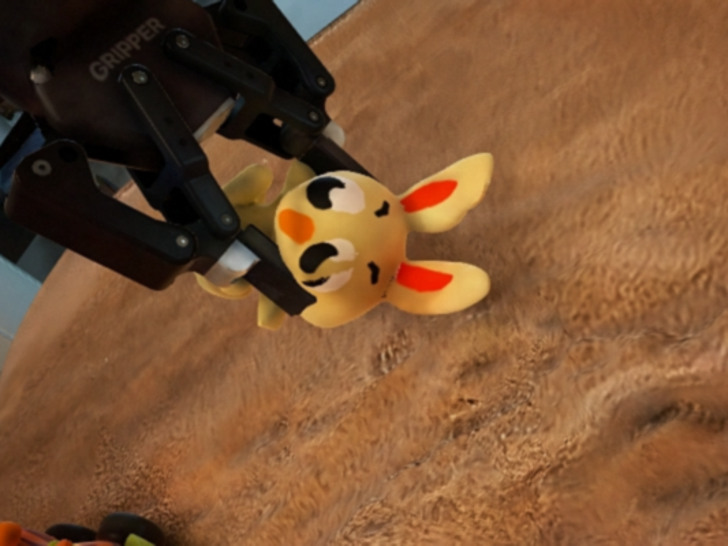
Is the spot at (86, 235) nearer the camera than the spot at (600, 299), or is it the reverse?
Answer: The spot at (86, 235)
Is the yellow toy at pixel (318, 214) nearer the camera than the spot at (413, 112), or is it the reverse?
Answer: The yellow toy at pixel (318, 214)
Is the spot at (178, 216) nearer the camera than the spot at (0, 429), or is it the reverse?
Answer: The spot at (178, 216)
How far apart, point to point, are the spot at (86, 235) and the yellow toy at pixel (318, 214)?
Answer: 8 cm
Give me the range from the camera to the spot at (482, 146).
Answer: 37 cm
